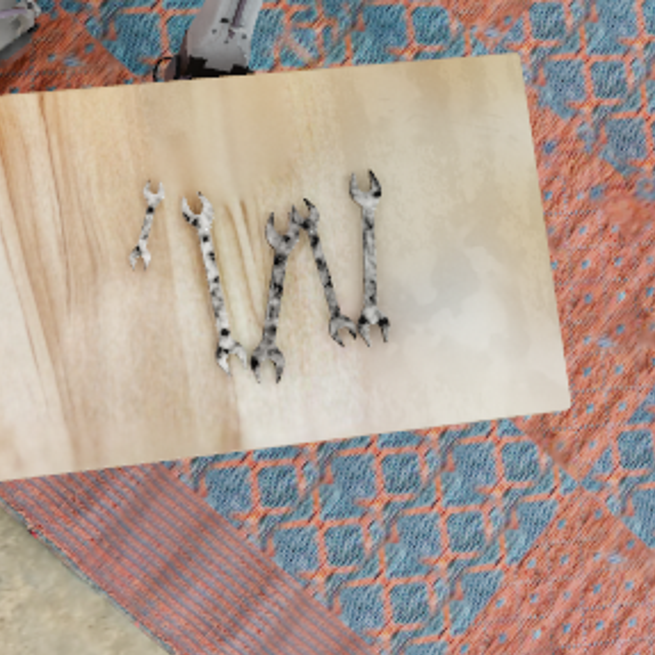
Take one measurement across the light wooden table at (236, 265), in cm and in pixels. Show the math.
Real size ≈ 37.5 cm
Edge pixels: (213, 77), (260, 449)
Size in the image = √((260 - 213)² + (449 - 77)²) = 375 px
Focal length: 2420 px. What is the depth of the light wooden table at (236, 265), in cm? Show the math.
Distance from the camera = focal length × real size / size in the image = 2420 × 37.5 / 375 = 242.0 cm
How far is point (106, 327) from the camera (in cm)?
237.2
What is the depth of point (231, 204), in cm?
241.6
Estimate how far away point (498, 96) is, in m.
2.50
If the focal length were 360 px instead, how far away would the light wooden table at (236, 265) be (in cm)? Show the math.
Distance from the camera = focal length × real size / size in the image = 360 × 37.5 / 375 = 36.0 cm
